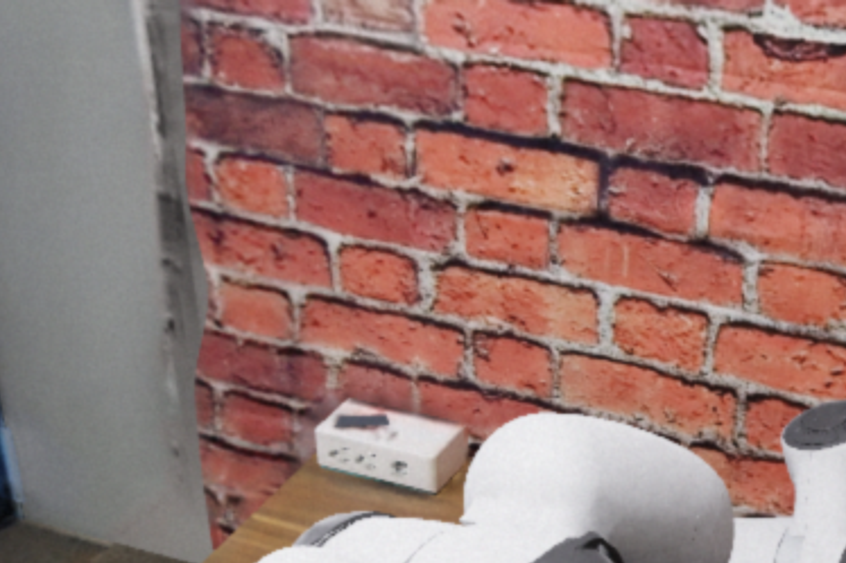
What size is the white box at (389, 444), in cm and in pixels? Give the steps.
Physical span ≈ 15.3 cm
Opposite edges: (318, 427), (465, 463)
Span in pixels = √((465 - 318)² + (463 - 427)²) = 151 px
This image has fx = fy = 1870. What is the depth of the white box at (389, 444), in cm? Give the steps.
Depth = focal length · physical span / span in pixels = 1870 · 15.3 / 151 = 189.5 cm
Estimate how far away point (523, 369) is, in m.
1.84
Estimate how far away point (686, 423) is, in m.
1.77
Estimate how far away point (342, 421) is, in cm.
189.7
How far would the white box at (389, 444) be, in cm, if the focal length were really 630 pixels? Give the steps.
Depth = focal length · physical span / span in pixels = 630 · 15.3 / 151 = 63.8 cm
